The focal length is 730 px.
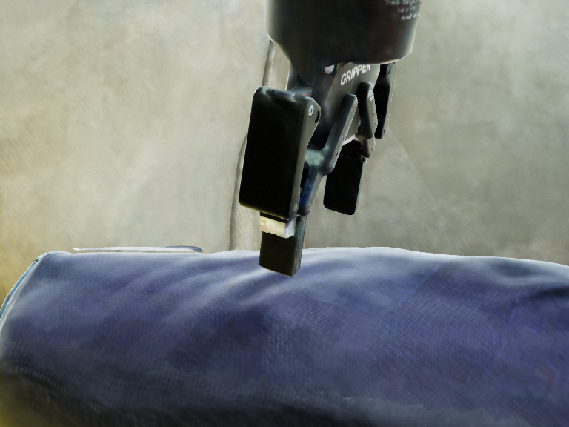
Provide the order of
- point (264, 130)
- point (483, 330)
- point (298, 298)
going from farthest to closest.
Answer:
point (298, 298)
point (483, 330)
point (264, 130)

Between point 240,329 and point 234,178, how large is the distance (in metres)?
0.255

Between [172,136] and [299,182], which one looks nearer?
[299,182]

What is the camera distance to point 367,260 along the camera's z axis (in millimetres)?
447

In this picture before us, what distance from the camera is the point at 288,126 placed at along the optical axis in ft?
1.090

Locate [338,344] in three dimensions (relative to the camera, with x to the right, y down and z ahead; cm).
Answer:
(2.8, 6.7, 37.5)

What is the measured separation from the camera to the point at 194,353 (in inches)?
15.77

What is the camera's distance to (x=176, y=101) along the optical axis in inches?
24.21

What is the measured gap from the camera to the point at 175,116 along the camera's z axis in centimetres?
61.7

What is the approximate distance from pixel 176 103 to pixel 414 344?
330 millimetres

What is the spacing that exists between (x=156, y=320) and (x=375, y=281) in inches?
5.07

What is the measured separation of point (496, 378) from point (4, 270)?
17.56 inches

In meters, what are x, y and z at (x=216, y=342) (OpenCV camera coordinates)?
(-0.037, 0.070, 0.400)

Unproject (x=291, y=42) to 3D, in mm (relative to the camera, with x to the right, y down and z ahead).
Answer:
(3, -82, 354)

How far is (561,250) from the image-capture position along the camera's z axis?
52.9 centimetres

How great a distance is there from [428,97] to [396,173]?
0.062 metres

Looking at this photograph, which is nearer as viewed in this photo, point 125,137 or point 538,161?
point 538,161

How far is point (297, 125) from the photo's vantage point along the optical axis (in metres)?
0.330

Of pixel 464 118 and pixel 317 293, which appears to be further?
pixel 464 118

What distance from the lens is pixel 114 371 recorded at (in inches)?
16.45

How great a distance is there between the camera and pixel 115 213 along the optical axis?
24.60 inches

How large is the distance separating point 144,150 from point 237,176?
0.082 m

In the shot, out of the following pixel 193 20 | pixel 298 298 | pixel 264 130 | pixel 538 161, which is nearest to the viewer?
pixel 264 130
